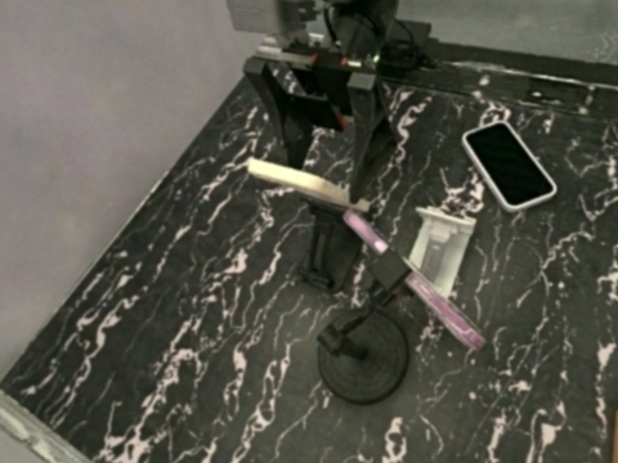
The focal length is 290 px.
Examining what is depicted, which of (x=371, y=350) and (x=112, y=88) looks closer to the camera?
(x=371, y=350)

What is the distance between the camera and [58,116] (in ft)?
1.625

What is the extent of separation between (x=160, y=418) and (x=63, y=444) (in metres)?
0.171

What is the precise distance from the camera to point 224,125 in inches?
24.90

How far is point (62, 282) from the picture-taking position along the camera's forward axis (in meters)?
0.572

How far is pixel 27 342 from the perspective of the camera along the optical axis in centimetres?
57.0

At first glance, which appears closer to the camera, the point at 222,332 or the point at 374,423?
the point at 374,423

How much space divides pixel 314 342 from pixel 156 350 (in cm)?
22.5

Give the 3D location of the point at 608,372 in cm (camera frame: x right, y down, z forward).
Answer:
(32.6, 15.3, 23.2)

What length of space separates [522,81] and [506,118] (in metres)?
0.095

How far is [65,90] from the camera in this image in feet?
1.613

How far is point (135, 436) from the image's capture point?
40.1 centimetres

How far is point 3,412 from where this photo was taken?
0.521m

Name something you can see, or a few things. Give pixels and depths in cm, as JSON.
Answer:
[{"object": "black phone stand", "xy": [326, 254], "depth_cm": 37.0}, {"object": "black round base stand", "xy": [370, 376], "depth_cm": 30.9}]

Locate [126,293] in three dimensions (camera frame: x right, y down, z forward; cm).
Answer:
(-25.5, 10.2, 51.5)

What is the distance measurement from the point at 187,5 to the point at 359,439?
70.7cm

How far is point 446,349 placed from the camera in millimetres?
306

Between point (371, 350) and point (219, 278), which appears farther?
point (219, 278)
